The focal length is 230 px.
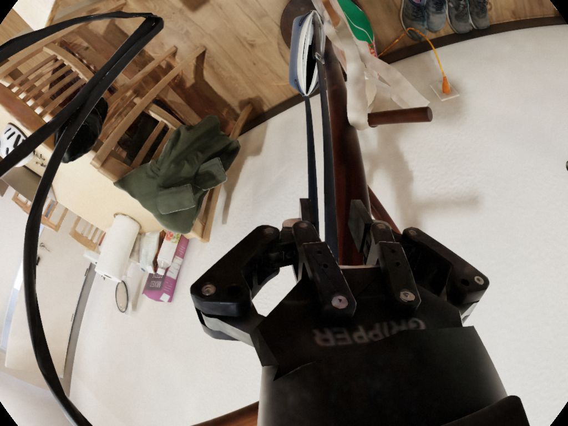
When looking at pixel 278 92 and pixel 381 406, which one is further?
pixel 278 92

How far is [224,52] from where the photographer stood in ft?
3.223

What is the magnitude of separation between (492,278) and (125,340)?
1.620 metres

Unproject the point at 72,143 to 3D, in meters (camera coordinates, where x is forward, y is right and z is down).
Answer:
(0.462, -0.612, -0.201)

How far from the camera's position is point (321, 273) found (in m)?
0.085

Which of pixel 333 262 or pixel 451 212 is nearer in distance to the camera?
pixel 333 262

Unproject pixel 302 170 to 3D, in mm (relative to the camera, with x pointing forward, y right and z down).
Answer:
(808, 65, -150)

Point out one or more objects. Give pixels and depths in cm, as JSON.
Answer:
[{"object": "dark green jacket", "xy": [185, 181], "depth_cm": 63.9}, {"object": "chair", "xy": [67, 59], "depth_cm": 46.0}, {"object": "blue bag", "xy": [300, 52], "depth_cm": 44.7}, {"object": "tote bag", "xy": [345, 47], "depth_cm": 32.0}, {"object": "paper towel roll", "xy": [120, 250], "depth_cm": 84.8}]

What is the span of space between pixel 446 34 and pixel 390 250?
128.5 cm

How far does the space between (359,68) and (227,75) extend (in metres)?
1.039

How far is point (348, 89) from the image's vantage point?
0.298m

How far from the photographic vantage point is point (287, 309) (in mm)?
79

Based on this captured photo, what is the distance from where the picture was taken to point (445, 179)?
0.467 metres

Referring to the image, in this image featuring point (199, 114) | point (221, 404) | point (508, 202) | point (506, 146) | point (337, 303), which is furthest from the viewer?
point (199, 114)

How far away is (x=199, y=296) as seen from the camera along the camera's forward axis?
0.078 metres

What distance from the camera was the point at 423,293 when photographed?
0.267 feet

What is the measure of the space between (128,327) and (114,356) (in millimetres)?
294

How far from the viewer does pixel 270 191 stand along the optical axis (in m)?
0.855
